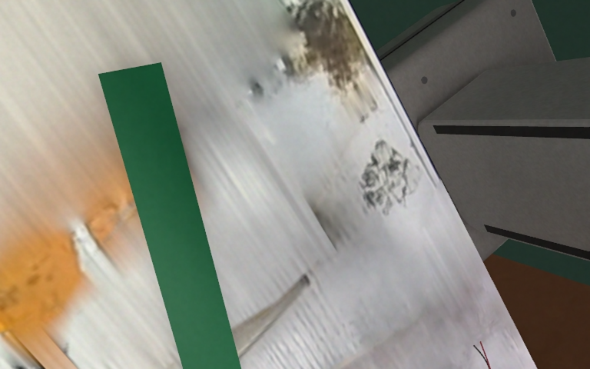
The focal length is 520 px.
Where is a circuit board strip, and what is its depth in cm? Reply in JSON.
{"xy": [177, 269], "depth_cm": 27.5}
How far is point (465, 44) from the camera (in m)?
0.86
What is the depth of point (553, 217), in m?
0.69
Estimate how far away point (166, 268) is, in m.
0.27
